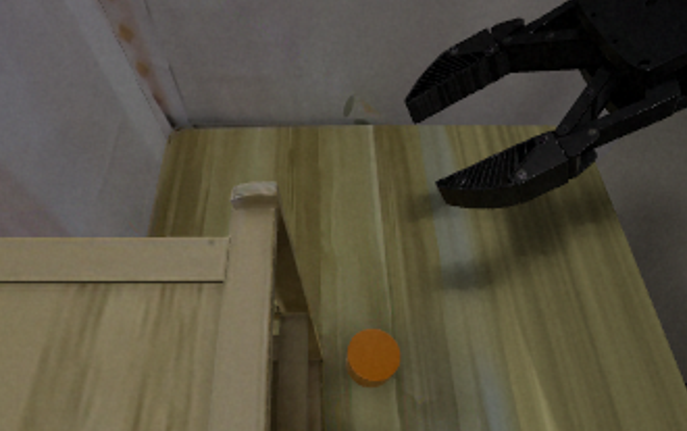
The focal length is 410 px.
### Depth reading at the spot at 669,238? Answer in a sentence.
The range from the camera to the spot at 669,238 is 1447 mm.

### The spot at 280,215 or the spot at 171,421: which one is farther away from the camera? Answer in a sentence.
Between the spot at 280,215 and the spot at 171,421, the more distant from the lens is the spot at 280,215.

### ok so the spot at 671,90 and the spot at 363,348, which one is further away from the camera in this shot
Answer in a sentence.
Between the spot at 671,90 and the spot at 363,348, the one lying at greater depth is the spot at 363,348.

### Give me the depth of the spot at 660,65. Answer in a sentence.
Along the camera's viewing axis, the spot at 660,65 is 238 mm out.

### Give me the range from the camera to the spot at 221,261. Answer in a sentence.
From the lens, the spot at 221,261 is about 165 mm away.

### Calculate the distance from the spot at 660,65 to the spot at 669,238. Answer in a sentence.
Between the spot at 660,65 and the spot at 669,238, the distance is 1524 mm.

